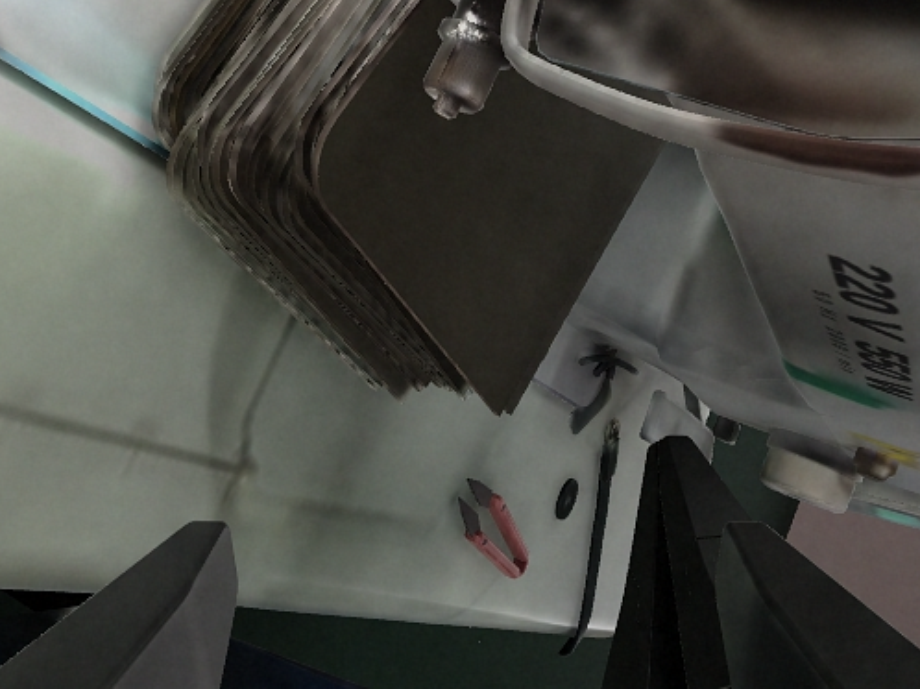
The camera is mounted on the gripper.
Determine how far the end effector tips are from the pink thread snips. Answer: 0.430 m
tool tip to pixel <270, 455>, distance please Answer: 0.289 m
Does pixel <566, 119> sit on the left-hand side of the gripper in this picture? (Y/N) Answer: N
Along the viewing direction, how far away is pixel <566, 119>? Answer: 0.325 m
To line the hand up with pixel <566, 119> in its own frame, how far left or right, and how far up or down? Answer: 0.023 m to the right, then 0.045 m down
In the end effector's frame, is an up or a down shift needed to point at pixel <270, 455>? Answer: down
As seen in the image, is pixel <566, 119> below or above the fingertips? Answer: above
